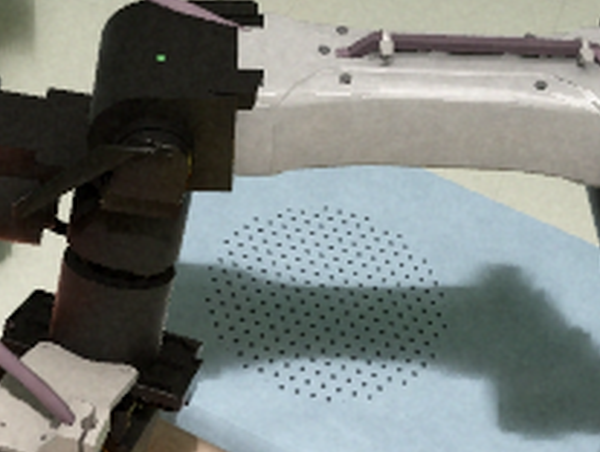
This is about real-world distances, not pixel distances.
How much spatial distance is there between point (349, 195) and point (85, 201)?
0.579 meters

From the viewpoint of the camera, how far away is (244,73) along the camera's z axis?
51.6cm

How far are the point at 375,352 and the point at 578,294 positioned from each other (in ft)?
0.679

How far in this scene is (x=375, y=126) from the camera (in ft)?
1.746

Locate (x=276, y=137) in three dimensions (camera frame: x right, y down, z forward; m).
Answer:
(-0.010, -0.039, 0.527)

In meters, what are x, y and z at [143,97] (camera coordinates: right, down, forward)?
(-0.065, -0.054, 0.502)

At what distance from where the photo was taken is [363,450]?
0.960 m

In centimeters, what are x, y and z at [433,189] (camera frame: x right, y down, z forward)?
(12.7, -3.5, 115.8)

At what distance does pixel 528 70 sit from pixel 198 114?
14.6cm

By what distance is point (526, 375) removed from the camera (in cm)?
103.0

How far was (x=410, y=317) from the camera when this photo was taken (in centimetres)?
105.3

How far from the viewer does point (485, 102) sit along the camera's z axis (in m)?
0.525

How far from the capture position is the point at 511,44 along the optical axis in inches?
20.75

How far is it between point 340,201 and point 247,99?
0.626 m

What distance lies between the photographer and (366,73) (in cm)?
52.5

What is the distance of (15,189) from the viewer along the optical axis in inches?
22.06

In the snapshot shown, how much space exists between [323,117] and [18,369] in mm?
167
